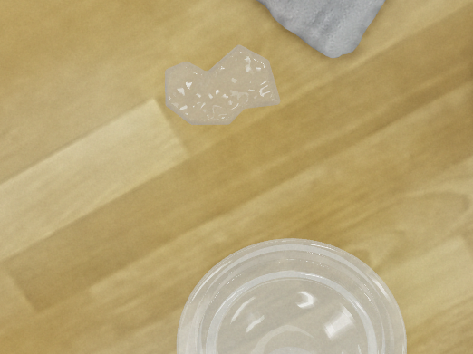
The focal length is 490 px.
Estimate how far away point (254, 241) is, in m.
0.204
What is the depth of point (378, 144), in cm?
19.7
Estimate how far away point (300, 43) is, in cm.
19.1
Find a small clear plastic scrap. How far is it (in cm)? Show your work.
Location: (192, 87)
Opposite edges: (165, 105), (272, 72)
Apparent size = √((272 − 165)² + (105 − 72)²) = 112 px
Physical size ≈ 4.4 cm
Distance = focal length × physical size / apparent size = 490 × 4.4 / 112 = 19.2 cm
